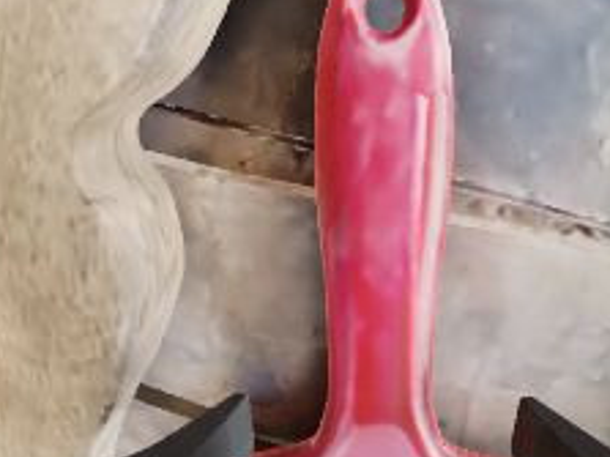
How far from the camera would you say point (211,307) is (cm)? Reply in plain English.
Around 12.7 centimeters.
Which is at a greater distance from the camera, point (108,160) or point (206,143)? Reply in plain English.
I'd go with point (206,143).
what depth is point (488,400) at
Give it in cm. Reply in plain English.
12.5 centimeters.
